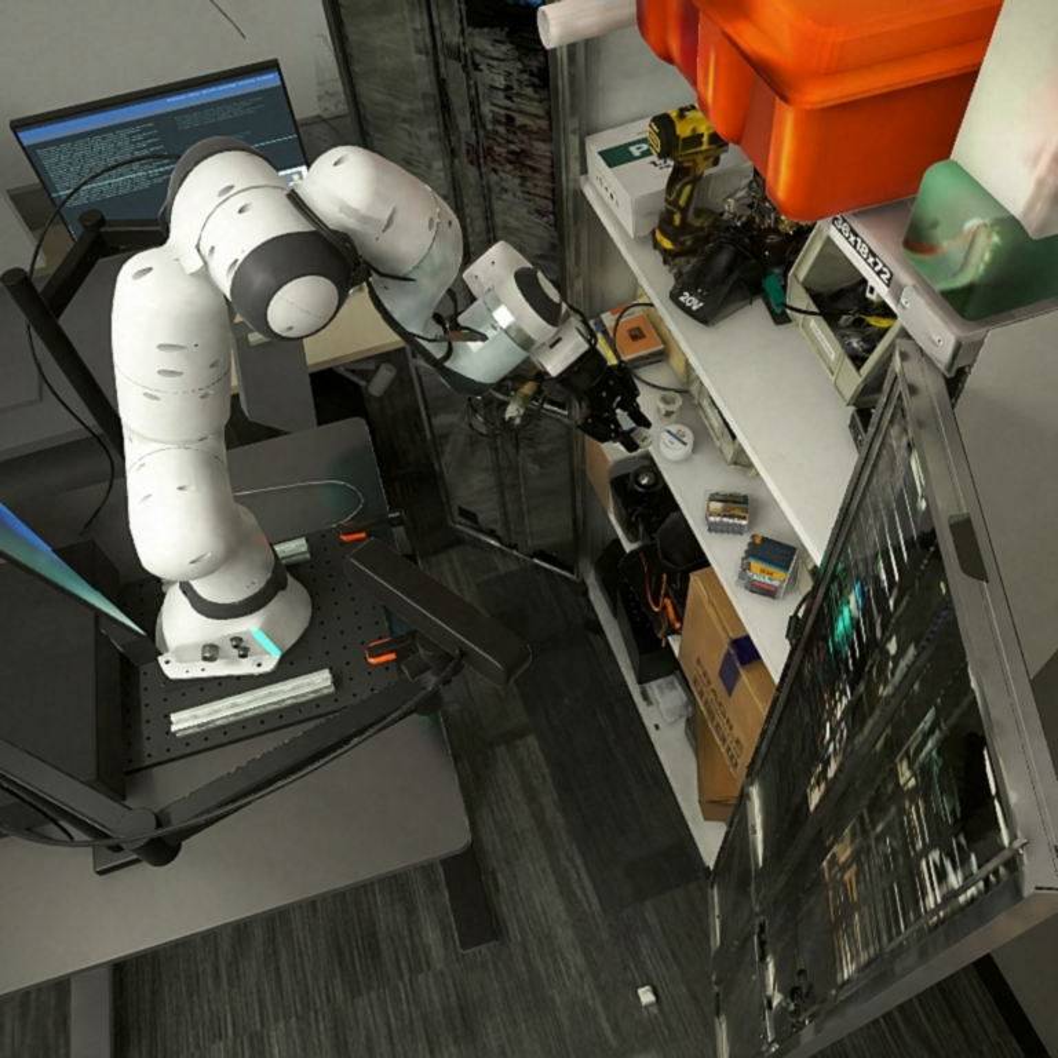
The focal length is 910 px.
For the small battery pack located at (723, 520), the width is 0.08 m.
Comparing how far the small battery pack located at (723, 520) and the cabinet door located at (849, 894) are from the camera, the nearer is the cabinet door.
